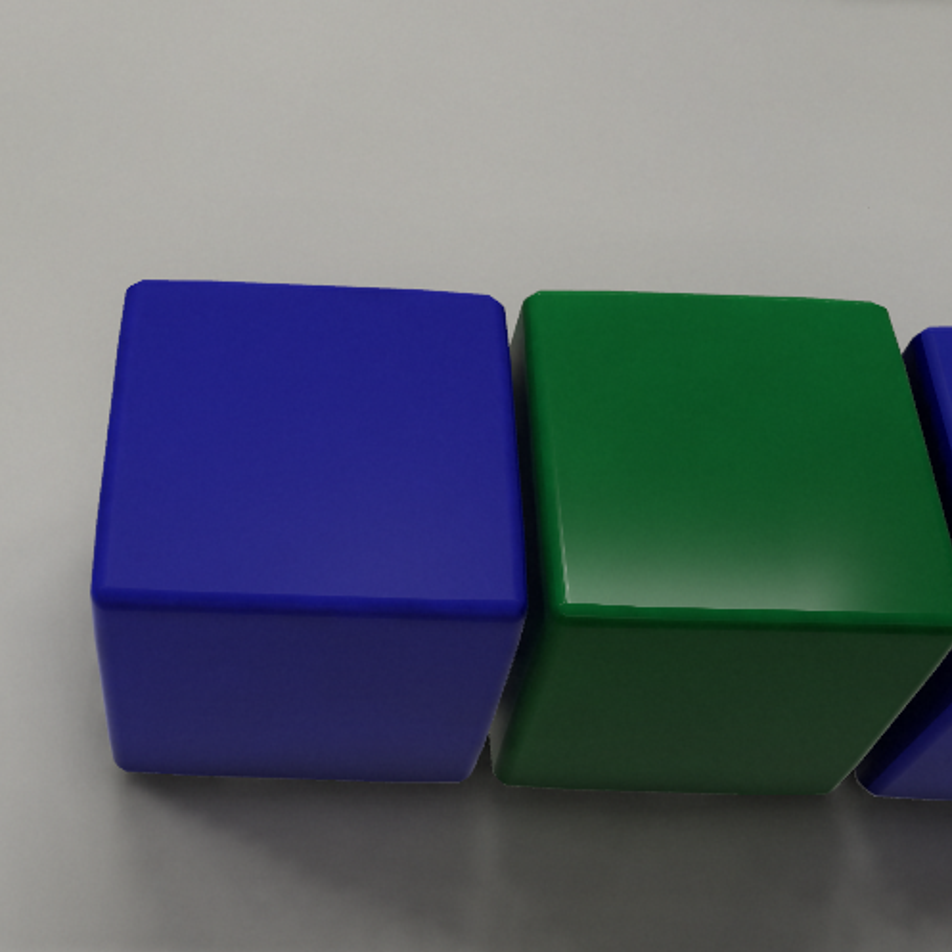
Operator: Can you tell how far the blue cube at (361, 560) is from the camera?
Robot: Approximately 0.172 meters.
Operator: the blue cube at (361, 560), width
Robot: Approximately 0.050 meters.
